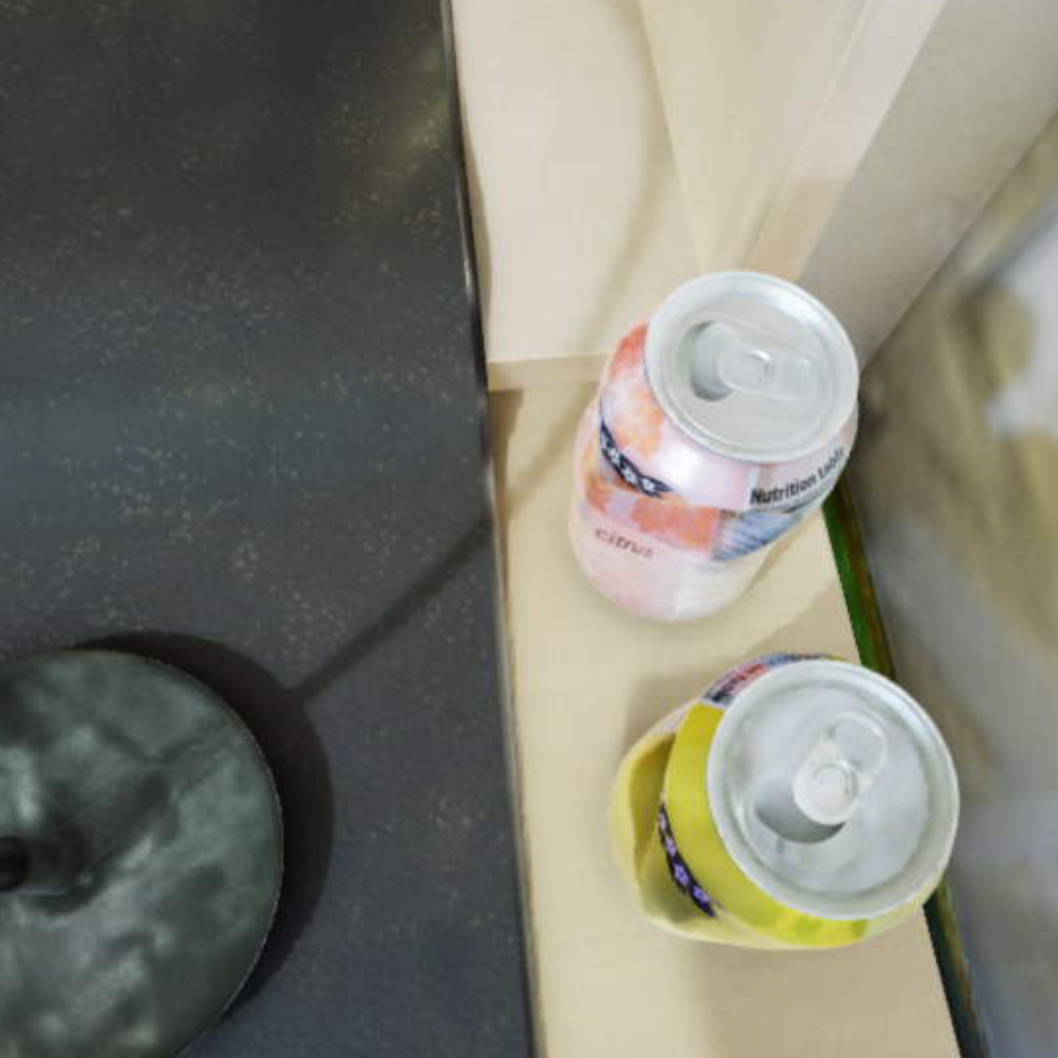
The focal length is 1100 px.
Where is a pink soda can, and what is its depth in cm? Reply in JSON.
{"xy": [758, 431], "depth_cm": 26.7}
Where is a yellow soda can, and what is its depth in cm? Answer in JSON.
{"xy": [844, 846], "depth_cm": 30.1}
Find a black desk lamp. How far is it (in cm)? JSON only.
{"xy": [73, 880], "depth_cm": 30.0}
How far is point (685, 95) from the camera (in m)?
0.39
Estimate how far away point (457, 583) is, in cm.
36.4
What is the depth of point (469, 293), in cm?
37.7
